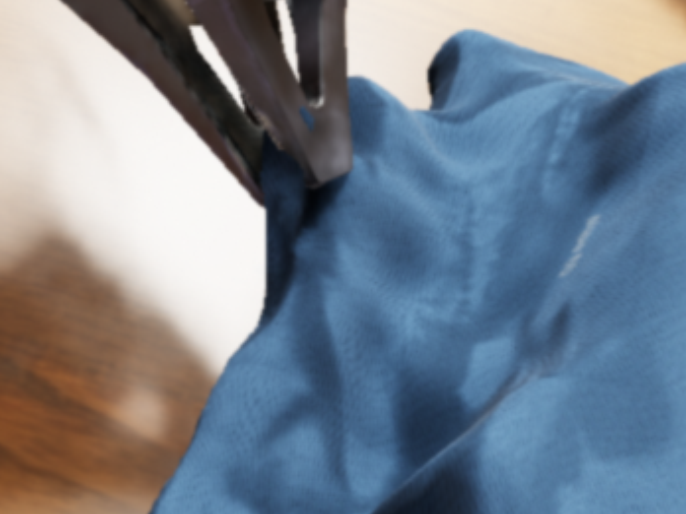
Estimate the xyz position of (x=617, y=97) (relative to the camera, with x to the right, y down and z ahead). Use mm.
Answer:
(66, -38, 256)

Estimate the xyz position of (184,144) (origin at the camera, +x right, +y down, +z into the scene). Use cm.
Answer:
(-4.5, -3.2, 31.3)

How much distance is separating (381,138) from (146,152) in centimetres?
9.4

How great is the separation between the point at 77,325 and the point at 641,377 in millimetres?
144

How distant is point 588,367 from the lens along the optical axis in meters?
0.184

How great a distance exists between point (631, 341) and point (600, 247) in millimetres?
37

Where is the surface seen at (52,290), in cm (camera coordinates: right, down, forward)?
(-7.2, 0.8, 27.5)

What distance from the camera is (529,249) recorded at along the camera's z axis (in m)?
0.242

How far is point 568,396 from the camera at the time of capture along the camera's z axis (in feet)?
0.589

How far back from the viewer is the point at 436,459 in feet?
0.573

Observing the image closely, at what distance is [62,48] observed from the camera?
332 mm

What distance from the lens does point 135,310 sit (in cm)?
27.4

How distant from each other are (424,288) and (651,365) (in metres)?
0.066

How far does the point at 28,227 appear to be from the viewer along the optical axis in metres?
0.287

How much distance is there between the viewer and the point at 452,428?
0.216 meters

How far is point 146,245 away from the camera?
28.8 centimetres

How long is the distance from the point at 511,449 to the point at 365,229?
68 millimetres
